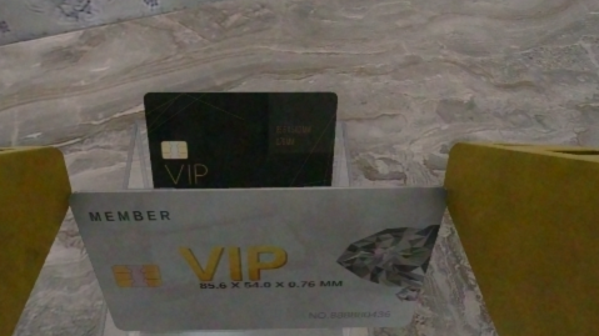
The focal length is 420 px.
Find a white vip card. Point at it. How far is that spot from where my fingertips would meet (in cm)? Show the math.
Where the fingertips would meet: pixel (258, 170), depth ≈ 9.4 cm
White vip card: pixel (246, 272), depth ≈ 10.8 cm
Forward = object depth - fingertip depth = 10.8 - 9.4 = 1.4 cm
Right of the fingertips ≈ -0.3 cm
Down from the fingertips ≈ 2.8 cm
Straight-line distance = √(forward² + right² + down²) = √(1.4² + (-0.3)² + 2.8²) = 3.1 cm
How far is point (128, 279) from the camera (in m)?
0.11
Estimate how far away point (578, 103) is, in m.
0.30
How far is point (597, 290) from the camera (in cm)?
5.2
